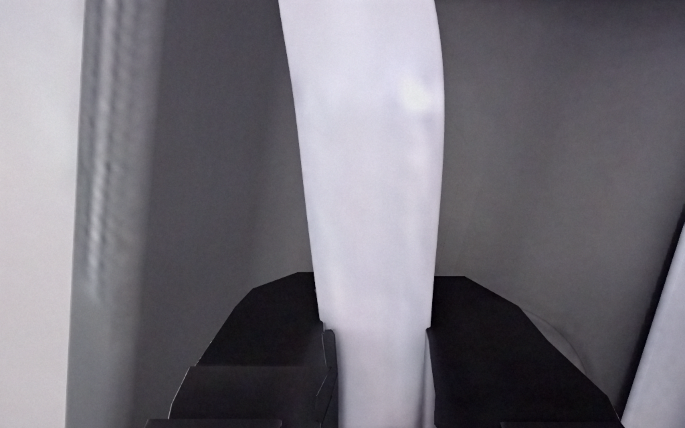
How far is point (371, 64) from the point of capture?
0.258 ft

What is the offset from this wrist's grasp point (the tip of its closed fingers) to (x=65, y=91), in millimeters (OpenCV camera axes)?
(-48, -38, 9)

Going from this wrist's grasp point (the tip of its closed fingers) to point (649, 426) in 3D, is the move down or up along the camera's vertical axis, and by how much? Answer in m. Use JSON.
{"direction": "down", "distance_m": 0.026}

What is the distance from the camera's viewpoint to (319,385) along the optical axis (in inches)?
3.08

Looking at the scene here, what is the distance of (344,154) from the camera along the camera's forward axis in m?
0.08

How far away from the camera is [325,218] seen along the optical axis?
0.09m

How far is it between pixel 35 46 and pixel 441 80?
0.230ft

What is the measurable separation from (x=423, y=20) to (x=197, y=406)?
0.04 meters

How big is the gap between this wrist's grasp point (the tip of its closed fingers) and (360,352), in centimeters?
1.8

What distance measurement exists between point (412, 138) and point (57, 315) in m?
0.08

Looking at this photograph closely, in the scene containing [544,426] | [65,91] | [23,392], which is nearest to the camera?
[544,426]

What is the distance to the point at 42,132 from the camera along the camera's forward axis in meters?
0.12

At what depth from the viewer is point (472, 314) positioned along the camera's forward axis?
9.4cm

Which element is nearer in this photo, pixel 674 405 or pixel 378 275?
pixel 378 275

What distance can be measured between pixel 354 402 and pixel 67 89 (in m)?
0.07

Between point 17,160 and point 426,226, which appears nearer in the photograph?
point 426,226

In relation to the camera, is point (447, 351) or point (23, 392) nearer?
point (447, 351)

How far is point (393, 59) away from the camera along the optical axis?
0.08 m

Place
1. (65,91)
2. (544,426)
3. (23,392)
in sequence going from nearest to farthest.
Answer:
(544,426)
(65,91)
(23,392)

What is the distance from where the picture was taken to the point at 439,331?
90mm

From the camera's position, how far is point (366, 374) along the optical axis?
3.64 inches

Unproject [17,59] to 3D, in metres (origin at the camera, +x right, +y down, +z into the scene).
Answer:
(-0.051, -0.024, 0.118)

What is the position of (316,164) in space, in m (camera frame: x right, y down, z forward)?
(-0.003, -0.005, 0.083)

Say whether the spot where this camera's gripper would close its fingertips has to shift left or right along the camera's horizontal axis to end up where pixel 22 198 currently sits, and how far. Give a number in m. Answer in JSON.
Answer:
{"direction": "left", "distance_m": 0.058}

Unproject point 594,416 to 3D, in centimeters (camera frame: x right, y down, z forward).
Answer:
(2.5, 2.0, 7.3)
